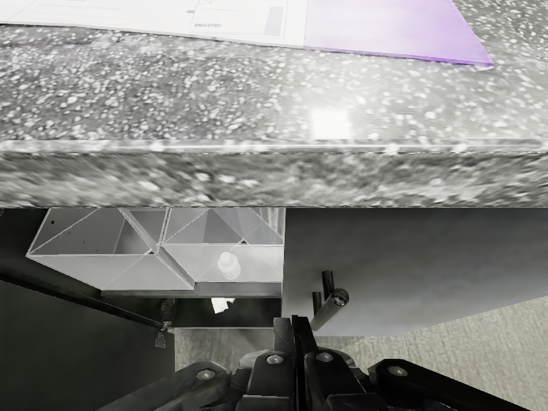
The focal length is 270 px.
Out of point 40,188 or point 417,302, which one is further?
point 417,302

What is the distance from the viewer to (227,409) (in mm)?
67

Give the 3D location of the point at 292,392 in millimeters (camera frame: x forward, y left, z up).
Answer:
(64, -4, -45)

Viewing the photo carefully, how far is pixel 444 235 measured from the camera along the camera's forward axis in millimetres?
165

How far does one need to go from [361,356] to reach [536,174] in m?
0.87

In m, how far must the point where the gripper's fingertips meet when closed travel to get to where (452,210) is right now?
0.10

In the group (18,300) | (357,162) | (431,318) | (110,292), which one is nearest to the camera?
(357,162)

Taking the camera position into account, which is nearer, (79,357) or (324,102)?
(324,102)

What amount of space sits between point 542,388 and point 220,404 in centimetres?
113.9

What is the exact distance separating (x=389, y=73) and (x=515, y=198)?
0.226 ft

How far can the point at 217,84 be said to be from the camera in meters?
0.09

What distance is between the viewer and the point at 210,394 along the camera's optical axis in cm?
6.6

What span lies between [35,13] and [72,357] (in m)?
0.40

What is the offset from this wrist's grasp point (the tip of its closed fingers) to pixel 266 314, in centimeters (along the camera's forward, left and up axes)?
(62.1, 2.9, -24.3)

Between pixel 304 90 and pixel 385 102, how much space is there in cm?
2.7

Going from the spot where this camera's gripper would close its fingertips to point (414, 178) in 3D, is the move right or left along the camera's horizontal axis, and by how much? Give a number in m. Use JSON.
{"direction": "right", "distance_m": 0.041}

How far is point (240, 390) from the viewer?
7.3 centimetres

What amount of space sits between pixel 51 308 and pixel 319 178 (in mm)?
406

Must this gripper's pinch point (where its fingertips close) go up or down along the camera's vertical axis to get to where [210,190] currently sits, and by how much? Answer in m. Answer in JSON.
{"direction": "up", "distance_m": 0.067}

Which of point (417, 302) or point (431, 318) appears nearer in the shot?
point (417, 302)

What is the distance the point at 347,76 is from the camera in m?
0.10

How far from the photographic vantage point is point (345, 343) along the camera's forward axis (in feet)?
2.68

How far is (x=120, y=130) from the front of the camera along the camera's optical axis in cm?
8.2

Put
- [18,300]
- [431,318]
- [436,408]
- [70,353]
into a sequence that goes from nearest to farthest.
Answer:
[436,408] < [18,300] < [70,353] < [431,318]

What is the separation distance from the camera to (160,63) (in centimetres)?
10.0

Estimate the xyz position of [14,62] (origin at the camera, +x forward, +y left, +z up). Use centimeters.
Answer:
(10.1, 9.9, 5.5)

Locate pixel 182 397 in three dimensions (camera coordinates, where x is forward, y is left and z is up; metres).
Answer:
(0.062, 0.022, -0.045)
